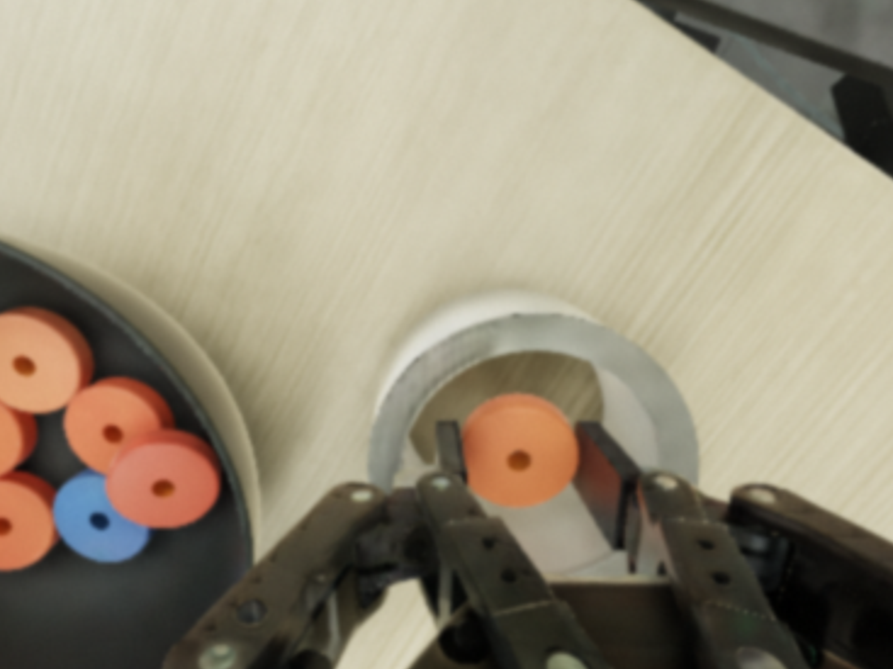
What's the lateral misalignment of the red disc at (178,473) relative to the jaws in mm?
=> 113 to the left
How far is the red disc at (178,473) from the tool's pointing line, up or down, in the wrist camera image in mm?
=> 14 down
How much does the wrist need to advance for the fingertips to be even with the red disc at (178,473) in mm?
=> 6
